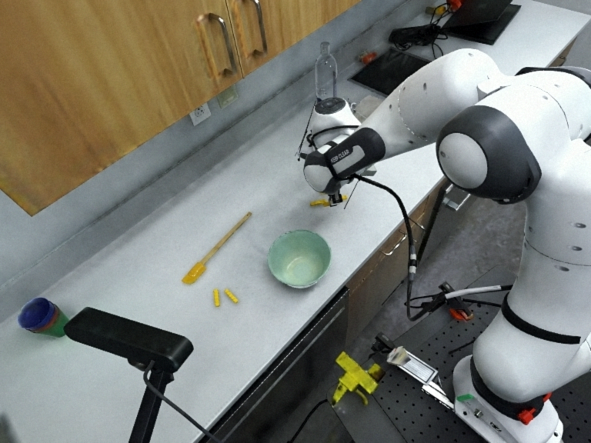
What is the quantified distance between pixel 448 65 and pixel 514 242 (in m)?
1.850

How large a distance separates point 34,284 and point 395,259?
1.174 m

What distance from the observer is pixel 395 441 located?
0.821 m

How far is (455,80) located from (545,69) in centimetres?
11.0

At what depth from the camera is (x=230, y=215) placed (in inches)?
46.03

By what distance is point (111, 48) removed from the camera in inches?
20.88

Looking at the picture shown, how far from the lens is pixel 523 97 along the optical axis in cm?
40.9

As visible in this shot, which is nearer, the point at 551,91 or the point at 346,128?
the point at 551,91

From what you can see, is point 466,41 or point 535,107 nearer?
point 535,107

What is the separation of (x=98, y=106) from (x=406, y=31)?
1.465 m

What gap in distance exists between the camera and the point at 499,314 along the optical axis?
0.546 metres

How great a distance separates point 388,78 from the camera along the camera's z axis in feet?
4.907

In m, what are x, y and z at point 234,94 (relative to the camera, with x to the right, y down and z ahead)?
(-0.197, -0.411, 1.201)

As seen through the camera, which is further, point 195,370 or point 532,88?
point 195,370

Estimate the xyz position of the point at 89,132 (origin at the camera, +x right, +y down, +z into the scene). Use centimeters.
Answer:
(-31.6, -13.7, 57.2)

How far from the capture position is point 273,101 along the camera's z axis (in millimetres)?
1346

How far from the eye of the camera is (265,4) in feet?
2.249
